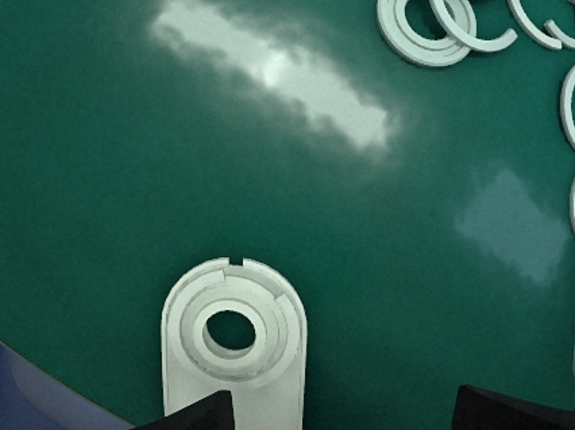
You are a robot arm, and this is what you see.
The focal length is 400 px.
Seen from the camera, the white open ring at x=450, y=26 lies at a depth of 13 centimetres.
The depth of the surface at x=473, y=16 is 13 centimetres.
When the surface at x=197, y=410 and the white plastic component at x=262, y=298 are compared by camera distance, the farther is the white plastic component at x=262, y=298.
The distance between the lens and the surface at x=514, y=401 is 7 centimetres.
